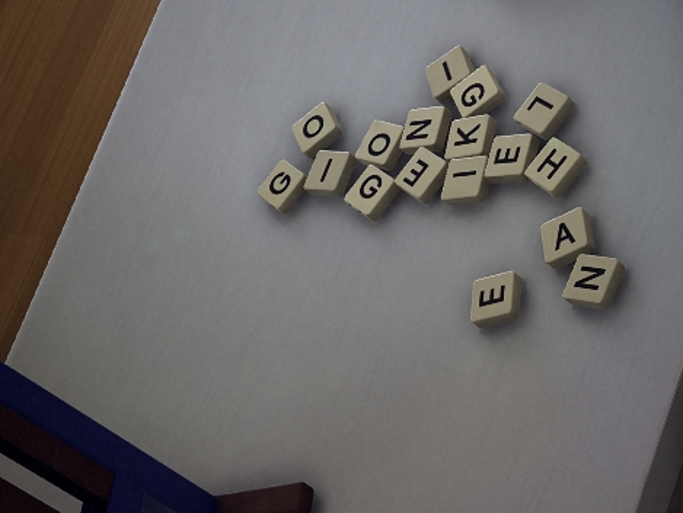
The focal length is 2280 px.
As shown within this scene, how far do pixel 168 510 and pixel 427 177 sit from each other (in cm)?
17.3

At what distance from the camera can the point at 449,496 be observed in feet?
2.81

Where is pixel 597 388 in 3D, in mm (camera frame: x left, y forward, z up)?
(-94, 840, -49)

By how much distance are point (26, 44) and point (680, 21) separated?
1500 millimetres

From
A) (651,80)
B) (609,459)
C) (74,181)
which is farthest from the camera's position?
(74,181)

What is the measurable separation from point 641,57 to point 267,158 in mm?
189

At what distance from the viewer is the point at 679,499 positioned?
834mm

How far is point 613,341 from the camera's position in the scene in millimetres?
846

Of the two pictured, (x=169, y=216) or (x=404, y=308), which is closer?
(x=404, y=308)

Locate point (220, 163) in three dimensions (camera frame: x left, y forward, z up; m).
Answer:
(0.054, 1.030, 0.042)

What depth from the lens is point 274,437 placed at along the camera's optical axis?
0.93 metres

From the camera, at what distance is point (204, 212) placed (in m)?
1.02

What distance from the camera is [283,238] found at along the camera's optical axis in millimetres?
981

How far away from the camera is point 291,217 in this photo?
0.98 meters

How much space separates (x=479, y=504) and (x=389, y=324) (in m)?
0.10

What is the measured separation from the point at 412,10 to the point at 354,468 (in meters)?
0.22

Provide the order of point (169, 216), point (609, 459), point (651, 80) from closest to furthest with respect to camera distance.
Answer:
point (609, 459), point (651, 80), point (169, 216)

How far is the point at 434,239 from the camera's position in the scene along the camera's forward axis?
92.7cm

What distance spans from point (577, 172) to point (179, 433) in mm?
204

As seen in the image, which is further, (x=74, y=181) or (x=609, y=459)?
(x=74, y=181)

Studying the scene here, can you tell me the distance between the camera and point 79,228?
3.506 ft

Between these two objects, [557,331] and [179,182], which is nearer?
[557,331]

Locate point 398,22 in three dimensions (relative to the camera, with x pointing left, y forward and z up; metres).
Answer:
(-0.025, 1.004, 0.103)
